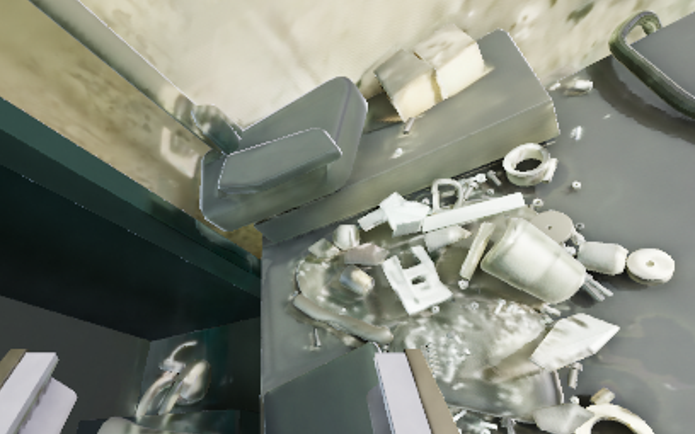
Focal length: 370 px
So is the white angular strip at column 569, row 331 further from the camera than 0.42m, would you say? No
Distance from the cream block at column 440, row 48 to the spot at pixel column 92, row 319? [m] 0.616
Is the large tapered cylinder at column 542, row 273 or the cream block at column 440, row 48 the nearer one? large tapered cylinder
